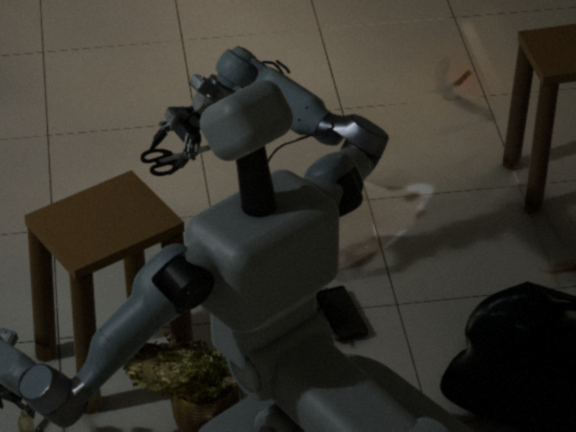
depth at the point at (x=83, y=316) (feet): 13.5
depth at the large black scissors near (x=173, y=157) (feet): 14.1
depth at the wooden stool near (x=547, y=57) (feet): 15.3
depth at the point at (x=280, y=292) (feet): 12.0
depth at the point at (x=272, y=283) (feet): 11.9
